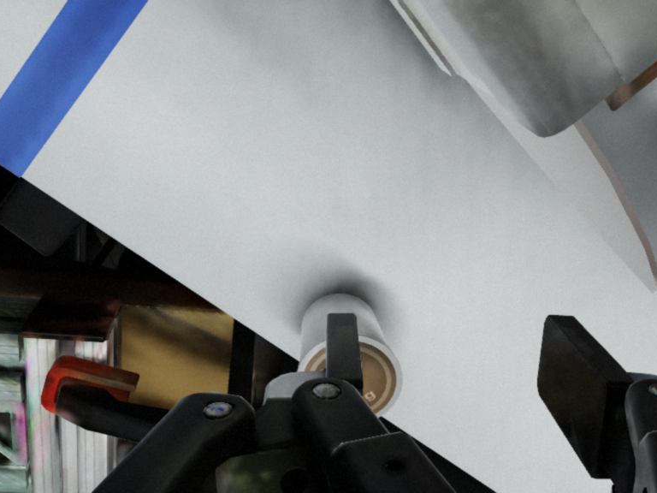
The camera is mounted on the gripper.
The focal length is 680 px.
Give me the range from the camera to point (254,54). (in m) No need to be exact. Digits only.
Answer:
0.28
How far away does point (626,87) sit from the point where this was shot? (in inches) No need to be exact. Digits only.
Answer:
9
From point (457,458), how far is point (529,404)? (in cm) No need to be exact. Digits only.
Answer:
5
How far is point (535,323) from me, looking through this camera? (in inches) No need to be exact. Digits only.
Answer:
13
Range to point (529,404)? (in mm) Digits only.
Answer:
355
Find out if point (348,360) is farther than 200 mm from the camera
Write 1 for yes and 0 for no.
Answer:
0
